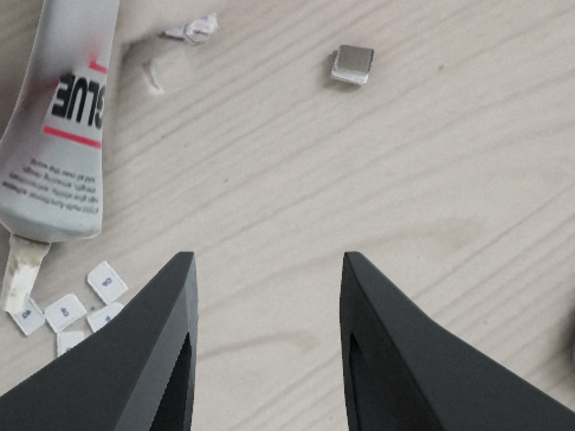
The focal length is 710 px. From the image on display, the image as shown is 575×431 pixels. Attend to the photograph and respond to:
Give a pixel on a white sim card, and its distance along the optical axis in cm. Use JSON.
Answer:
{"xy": [112, 290], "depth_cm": 23.2}

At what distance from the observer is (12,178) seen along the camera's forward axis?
0.194 m

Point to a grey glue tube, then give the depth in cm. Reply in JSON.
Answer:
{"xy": [47, 194], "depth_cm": 19.4}

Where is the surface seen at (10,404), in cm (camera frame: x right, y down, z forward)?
(-2.8, 1.9, 6.9)

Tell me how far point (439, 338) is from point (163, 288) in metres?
0.040

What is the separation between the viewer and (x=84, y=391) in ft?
0.237

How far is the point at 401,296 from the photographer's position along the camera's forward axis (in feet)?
0.332

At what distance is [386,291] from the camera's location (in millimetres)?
103

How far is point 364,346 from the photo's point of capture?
10.3 cm

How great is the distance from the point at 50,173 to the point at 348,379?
0.371 feet

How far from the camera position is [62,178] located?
0.195 m

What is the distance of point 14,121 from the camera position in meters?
0.195

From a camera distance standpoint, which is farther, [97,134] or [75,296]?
[75,296]

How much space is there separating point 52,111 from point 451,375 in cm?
14.6

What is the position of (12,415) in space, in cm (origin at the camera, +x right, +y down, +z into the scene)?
(-2.7, 1.9, 6.7)

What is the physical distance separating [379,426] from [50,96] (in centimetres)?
12.8

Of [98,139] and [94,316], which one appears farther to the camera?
[94,316]

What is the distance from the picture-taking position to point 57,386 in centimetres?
7.3

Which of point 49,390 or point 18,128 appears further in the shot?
point 18,128
